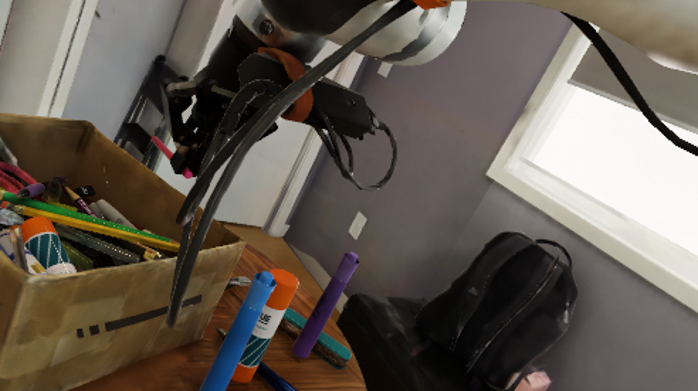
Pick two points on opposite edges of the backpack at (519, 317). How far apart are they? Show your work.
True span ≈ 37.7 cm
Edges: (468, 266), (548, 346)
Span in the image = √((548 − 468)² + (346 − 266)²) = 113 px
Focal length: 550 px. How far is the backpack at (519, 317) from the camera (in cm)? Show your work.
Distance from the camera = focal length × true span / span in the image = 550 × 37.7 / 113 = 183.5 cm
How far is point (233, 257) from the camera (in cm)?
47.5
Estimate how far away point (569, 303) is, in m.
1.790
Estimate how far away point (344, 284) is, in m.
0.533
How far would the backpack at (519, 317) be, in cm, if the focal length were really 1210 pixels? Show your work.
Distance from the camera = focal length × true span / span in the image = 1210 × 37.7 / 113 = 403.7 cm
